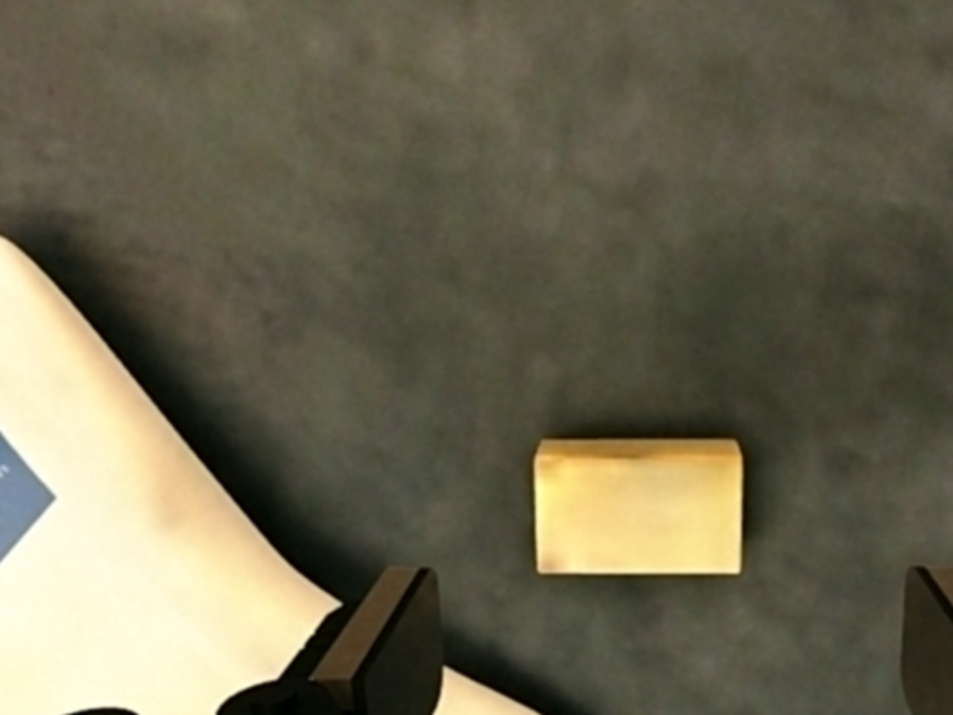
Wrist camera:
### The small block: how long?
Options: 7.1 cm | 4.1 cm | 1.3 cm | 2.3 cm
4.1 cm

### Width of the small block greater than 1 cm?
Options: No | Yes
Yes

### The small block — depth?
Options: 27.8 cm | 19.3 cm | 40.0 cm | 57.6 cm
19.3 cm

